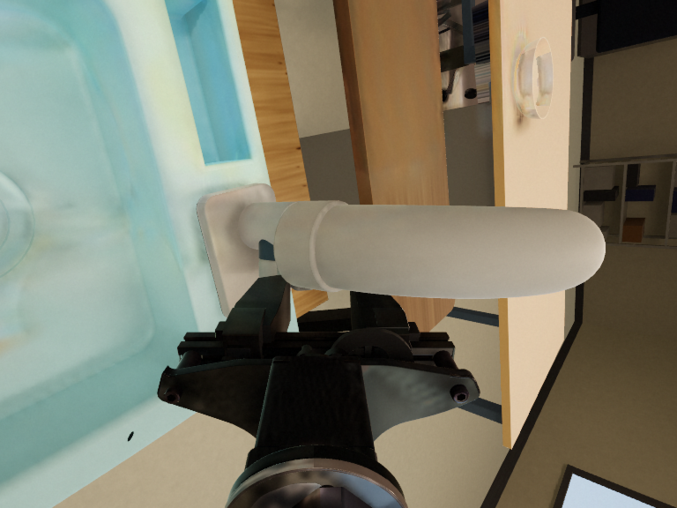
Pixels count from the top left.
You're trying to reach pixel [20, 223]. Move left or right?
left

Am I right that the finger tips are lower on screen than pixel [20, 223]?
yes

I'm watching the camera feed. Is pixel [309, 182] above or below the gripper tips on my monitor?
above

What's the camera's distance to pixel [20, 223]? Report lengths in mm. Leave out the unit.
201

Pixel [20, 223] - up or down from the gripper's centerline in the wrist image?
up

